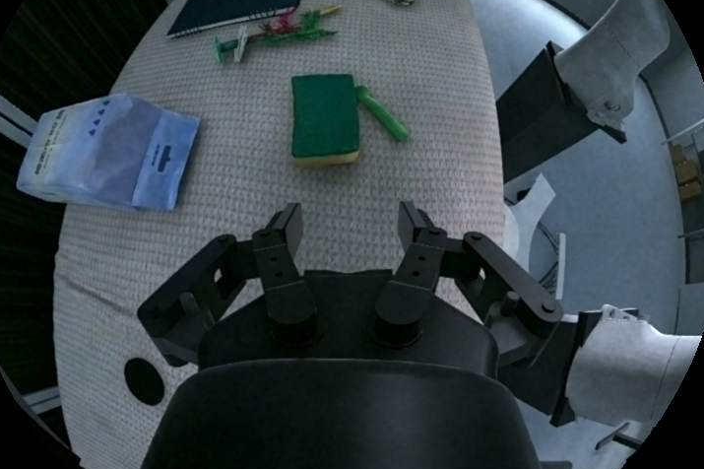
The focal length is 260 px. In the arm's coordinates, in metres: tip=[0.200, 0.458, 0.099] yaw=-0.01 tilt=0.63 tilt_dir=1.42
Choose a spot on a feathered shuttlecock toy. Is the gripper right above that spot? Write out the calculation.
Feathered shuttlecock toy: at (247, 39)
Spot straight below the gripper: (342, 236)
Gap right in the image ~ -0.120 m
Gap up in the image ~ 0.240 m
Image right, in the arm's axes = (cos(yaw), sin(yaw)) = (cos(-0.01), sin(-0.01)) = (1.000, -0.010)
Image up, in the arm's axes = (-sin(yaw), cos(yaw)) = (0.010, 1.000)
Move = gap right * image right + gap up * image up = -0.120 * (1.000, -0.010) + 0.240 * (0.010, 1.000) = (-0.118, 0.241) m
Target = tip + move = (0.200, 0.458) + (-0.118, 0.241) = (0.082, 0.699) m
Length of the move = sqrt((-0.118)**2 + 0.241**2) = 0.268 m
Lined up (within 0.02 m)? 0.268 >= 0.02, so no
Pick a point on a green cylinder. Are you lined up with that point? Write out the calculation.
Green cylinder: at (383, 118)
Spot straight below the gripper: (342, 236)
Gap right in the image ~ 0.043 m
Gap up in the image ~ 0.120 m
Image right, in the arm's axes = (cos(yaw), sin(yaw)) = (cos(-0.01), sin(-0.01)) = (1.000, -0.010)
Image up, in the arm's axes = (-sin(yaw), cos(yaw)) = (0.010, 1.000)
Move = gap right * image right + gap up * image up = 0.043 * (1.000, -0.010) + 0.120 * (0.010, 1.000) = (0.044, 0.120) m
Target = tip + move = (0.200, 0.458) + (0.044, 0.120) = (0.244, 0.578) m
Length of the move = sqrt(0.044**2 + 0.120**2) = 0.128 m
Lined up (within 0.02 m)? 0.128 >= 0.02, so no
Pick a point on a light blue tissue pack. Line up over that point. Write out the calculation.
Light blue tissue pack: at (69, 144)
Spot straight below the gripper: (342, 236)
Gap right in the image ~ -0.297 m
Gap up in the image ~ 0.076 m
Image right, in the arm's axes = (cos(yaw), sin(yaw)) = (cos(-0.01), sin(-0.01)) = (1.000, -0.010)
Image up, in the arm's axes = (-sin(yaw), cos(yaw)) = (0.010, 1.000)
Move = gap right * image right + gap up * image up = -0.297 * (1.000, -0.010) + 0.076 * (0.010, 1.000) = (-0.296, 0.079) m
Target = tip + move = (0.200, 0.458) + (-0.296, 0.079) = (-0.096, 0.537) m
Length of the move = sqrt((-0.296)**2 + 0.079**2) = 0.306 m
Lined up to begin with (within 0.02 m)? 0.306 >= 0.02, so no
